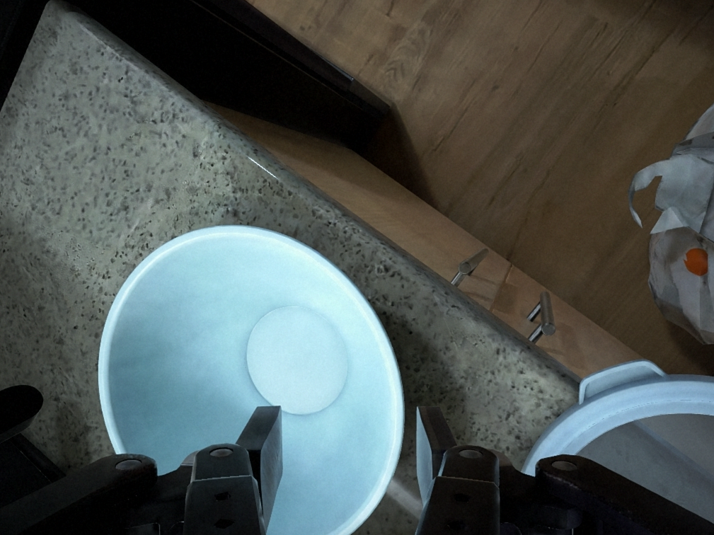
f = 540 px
Let me know the depth of the long black panel near (228, 6). In centimeters, please. Number only.

57.3

Point (528, 285) and point (170, 248): which one is nearer to the camera?

point (170, 248)

In this image, is point (628, 483) over 15 cm away from the camera?

No

what is distance of point (683, 42) to the camera
In centimeters, please. Number only.

102.1

what's the real distance point (170, 248) to the long black panel near (228, 6)
In centimeters, please. Number only.

38.7

What's the straight distance from point (683, 42) over to point (245, 371), in centimeters? Number only.

107.2

ok so point (245, 371) and point (388, 3), which one is further away from the camera in this shot

point (388, 3)

